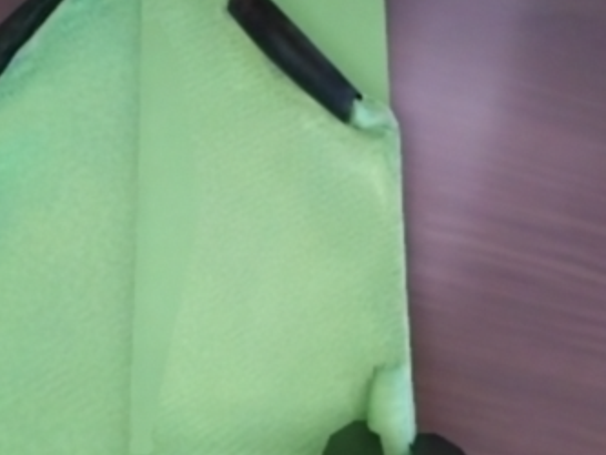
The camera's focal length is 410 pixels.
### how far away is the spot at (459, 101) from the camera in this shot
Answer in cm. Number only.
12.6

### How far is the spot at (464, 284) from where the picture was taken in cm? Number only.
11.8

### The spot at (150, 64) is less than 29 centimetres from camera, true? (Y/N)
Y.

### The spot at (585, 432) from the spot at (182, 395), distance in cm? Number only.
11.5

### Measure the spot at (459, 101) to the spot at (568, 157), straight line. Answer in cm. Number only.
3.9

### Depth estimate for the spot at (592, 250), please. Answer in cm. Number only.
11.8

